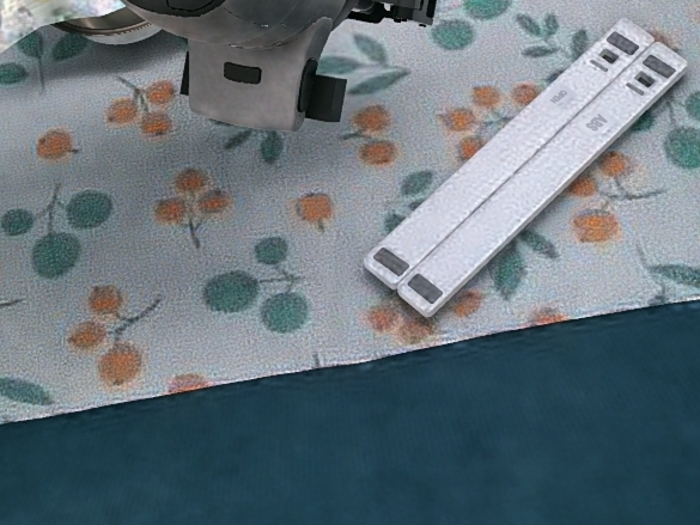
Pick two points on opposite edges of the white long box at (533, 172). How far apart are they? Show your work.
Physical span ≈ 6.2 cm
Edges: (497, 134), (558, 197)
Span in pixels = √((558 − 497)² + (197 − 134)²) = 88 px
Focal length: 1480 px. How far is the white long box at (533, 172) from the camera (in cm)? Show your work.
Distance from the camera = focal length × physical span / span in pixels = 1480 × 6.2 / 88 = 104.3 cm
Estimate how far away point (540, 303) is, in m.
0.947
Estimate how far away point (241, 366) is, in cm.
93.8
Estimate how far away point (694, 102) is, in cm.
102.4
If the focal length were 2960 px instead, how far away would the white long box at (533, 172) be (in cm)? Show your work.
Distance from the camera = focal length × physical span / span in pixels = 2960 × 6.2 / 88 = 208.5 cm
